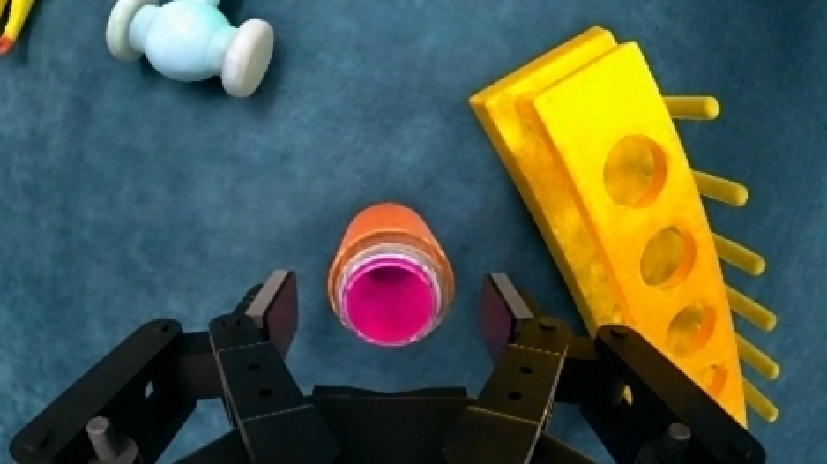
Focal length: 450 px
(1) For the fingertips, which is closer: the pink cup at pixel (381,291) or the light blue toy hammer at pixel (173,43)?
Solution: the pink cup
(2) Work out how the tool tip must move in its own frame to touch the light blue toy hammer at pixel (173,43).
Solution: left by 8.7 cm, then up by 9.4 cm, then forward by 2.8 cm
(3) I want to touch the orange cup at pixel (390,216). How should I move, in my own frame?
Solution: right by 0.0 cm, then up by 2.2 cm, then forward by 2.9 cm
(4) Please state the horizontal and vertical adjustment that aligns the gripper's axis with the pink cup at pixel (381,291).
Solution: left by 0.3 cm, then down by 1.4 cm
